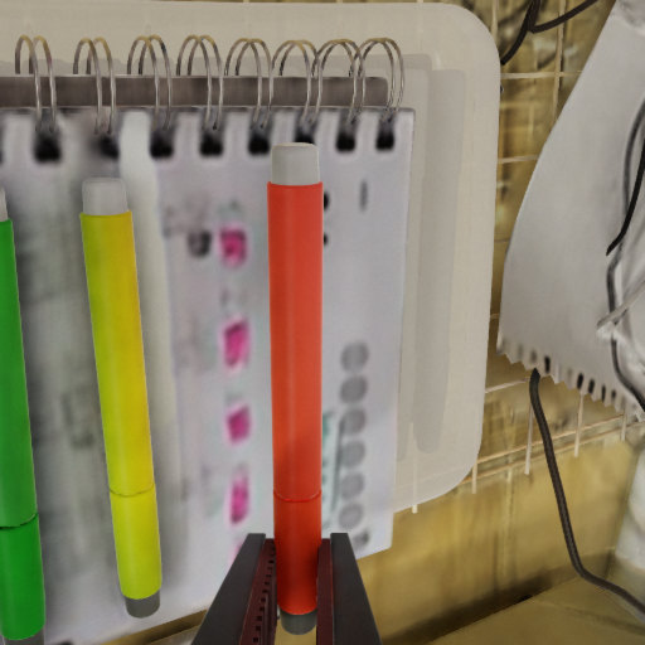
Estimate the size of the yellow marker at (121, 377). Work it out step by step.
True span ≈ 8.0 cm
Endpoints: (102, 177), (133, 494)
Span in the image = √((133 - 102)² + (494 - 177)²) = 319 px
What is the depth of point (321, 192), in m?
0.141
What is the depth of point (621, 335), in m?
0.354
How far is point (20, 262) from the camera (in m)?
0.161
